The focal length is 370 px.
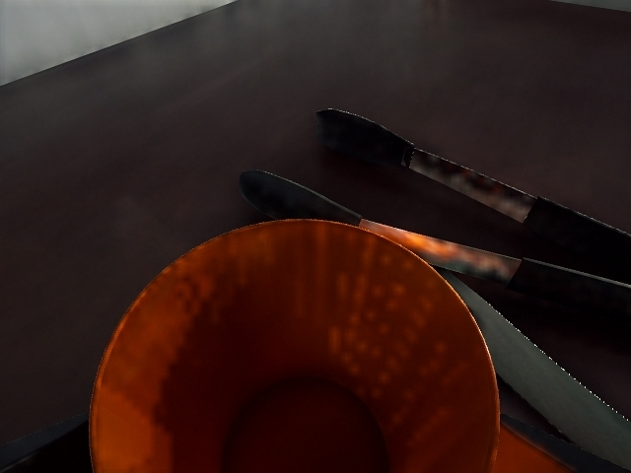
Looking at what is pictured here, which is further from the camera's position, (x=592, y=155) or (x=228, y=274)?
(x=592, y=155)

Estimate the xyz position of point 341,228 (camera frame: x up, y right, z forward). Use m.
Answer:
(0.002, 0.007, 0.099)

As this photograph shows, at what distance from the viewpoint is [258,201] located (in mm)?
209

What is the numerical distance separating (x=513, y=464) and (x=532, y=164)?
0.24 metres

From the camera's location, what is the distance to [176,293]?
0.09 meters

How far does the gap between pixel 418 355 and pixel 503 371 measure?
7.6 cm

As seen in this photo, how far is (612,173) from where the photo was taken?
0.836 feet

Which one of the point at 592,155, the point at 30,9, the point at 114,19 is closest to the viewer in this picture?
the point at 592,155

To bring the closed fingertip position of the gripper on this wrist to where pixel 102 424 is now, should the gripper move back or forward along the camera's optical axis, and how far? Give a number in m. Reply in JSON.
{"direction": "back", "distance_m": 0.020}

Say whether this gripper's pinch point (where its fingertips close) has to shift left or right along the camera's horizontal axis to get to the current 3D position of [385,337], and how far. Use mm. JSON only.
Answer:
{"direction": "right", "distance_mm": 26}

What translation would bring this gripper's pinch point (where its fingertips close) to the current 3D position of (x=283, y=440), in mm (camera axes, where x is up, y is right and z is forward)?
(-29, -7, 51)

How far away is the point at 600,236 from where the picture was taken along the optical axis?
0.19 m

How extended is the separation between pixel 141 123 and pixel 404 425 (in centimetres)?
28.8

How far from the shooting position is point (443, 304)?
8.8 centimetres

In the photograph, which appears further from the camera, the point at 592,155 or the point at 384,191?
the point at 592,155

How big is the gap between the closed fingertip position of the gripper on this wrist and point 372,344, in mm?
45

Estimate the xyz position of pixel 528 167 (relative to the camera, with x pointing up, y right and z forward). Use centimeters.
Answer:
(4.8, 14.8, 26.0)

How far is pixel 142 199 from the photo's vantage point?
0.770 feet

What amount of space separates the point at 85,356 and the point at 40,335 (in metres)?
0.03

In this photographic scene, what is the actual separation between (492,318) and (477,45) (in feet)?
1.20

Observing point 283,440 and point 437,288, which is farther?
point 283,440

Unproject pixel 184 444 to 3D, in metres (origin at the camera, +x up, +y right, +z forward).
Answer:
(-0.058, -0.036, 0.103)

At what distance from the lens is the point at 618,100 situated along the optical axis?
1.079 feet

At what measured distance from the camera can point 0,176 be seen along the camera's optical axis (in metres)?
0.25

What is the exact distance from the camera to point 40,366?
160 mm

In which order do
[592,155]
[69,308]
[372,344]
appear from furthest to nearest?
[592,155] > [69,308] > [372,344]

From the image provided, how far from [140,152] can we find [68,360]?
159 mm
